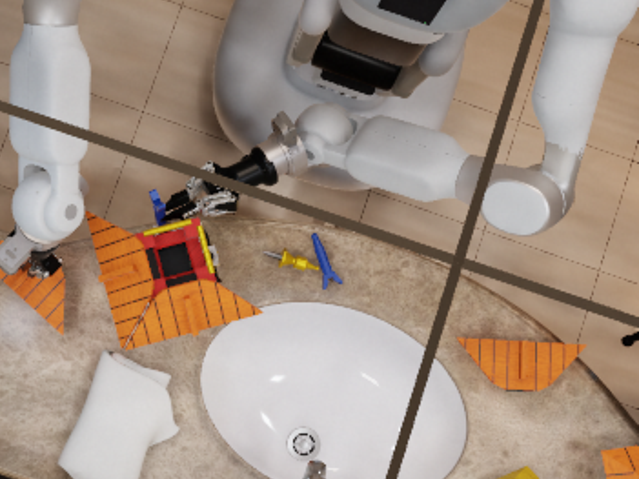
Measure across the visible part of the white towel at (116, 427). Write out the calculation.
True size ≈ 13.7 cm
Edge pixels: (81, 413), (156, 443)
Apparent size = sqrt((156 - 81)^2 + (443 - 413)^2) = 81 px
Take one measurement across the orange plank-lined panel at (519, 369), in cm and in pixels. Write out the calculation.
True size ≈ 8.6 cm
Edge pixels: (518, 391), (521, 340)
Apparent size = sqrt((521 - 518)^2 + (391 - 340)^2) = 51 px
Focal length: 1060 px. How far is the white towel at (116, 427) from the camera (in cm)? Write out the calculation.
Depth = focal length * true size / apparent size = 1060 * 13.7 / 81 = 179.3 cm
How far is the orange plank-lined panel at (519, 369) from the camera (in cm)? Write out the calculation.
Depth = focal length * true size / apparent size = 1060 * 8.6 / 51 = 178.7 cm
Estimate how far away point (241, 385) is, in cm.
195.5
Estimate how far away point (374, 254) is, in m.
1.846
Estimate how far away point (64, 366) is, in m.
1.812
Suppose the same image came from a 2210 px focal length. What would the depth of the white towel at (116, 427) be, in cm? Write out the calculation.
Depth = focal length * true size / apparent size = 2210 * 13.7 / 81 = 373.8 cm
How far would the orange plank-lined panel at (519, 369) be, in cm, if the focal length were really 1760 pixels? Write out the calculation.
Depth = focal length * true size / apparent size = 1760 * 8.6 / 51 = 296.8 cm
